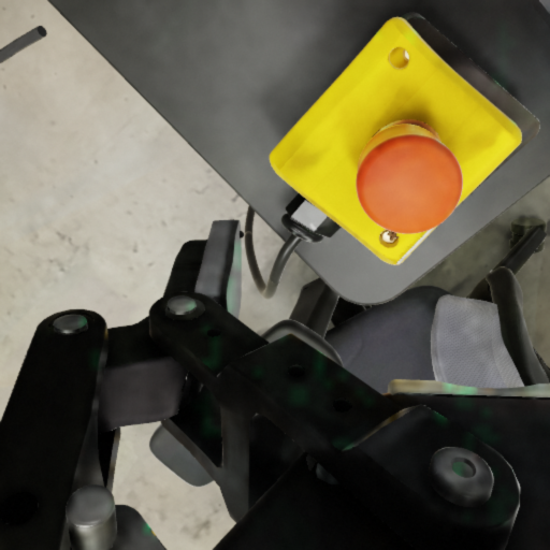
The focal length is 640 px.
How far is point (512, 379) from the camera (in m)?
0.632
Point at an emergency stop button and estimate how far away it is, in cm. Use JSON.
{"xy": [418, 170], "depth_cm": 22.1}
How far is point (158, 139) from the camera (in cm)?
114.6
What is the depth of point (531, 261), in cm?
118.7
